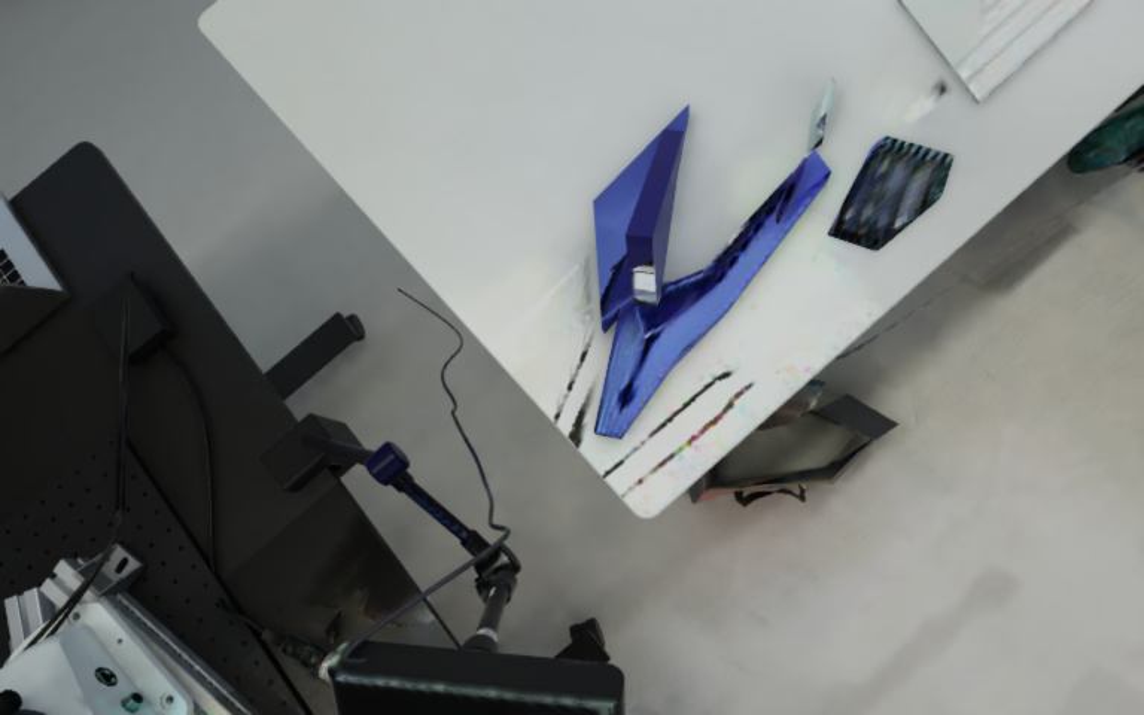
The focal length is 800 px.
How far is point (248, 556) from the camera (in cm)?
86.7
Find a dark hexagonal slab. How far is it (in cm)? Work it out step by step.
Position in the image: (879, 207)
Edge pixels: (867, 248), (919, 144)
Size in the image = sqrt((919 - 867)^2 + (248 - 144)^2) = 116 px
Actual size: about 11.5 cm
Distance = focal length * actual size / size in the image = 800 * 11.5 / 116 = 79.3 cm
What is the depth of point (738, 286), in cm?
74.3
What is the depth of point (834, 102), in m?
0.761
